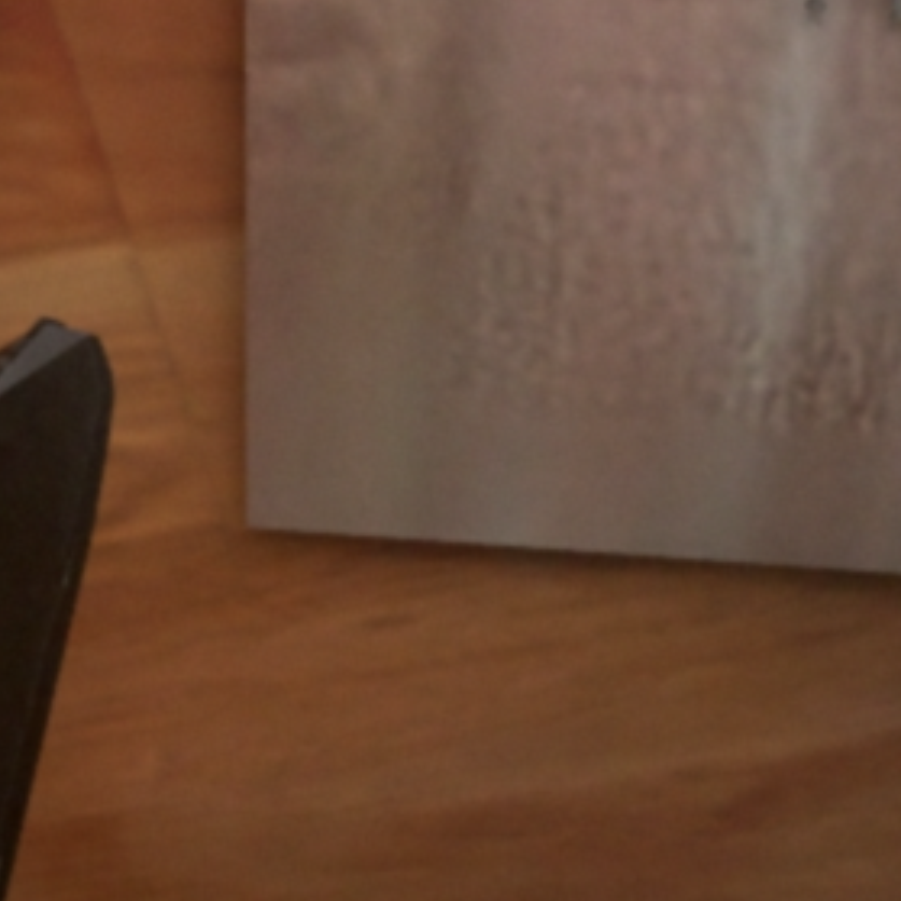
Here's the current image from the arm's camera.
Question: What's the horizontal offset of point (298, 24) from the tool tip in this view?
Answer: It's 5.2 cm left.

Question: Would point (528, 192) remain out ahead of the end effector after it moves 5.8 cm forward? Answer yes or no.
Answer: Yes.

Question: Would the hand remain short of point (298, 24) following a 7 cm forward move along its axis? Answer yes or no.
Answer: Yes.

